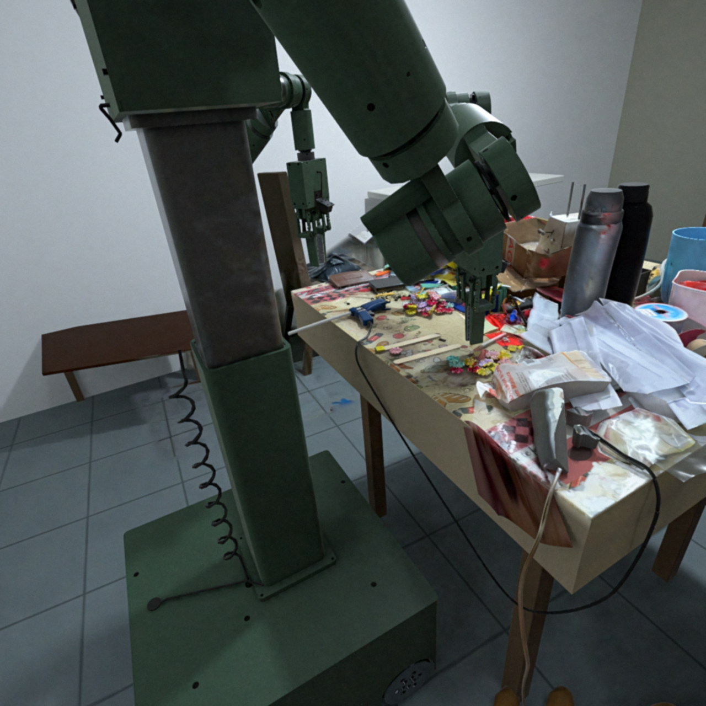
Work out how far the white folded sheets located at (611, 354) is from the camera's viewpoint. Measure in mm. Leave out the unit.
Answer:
644
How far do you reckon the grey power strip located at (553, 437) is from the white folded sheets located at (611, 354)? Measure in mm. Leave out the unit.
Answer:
221
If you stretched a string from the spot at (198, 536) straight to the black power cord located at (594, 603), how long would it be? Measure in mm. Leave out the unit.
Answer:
852
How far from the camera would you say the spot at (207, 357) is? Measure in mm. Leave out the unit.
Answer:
671
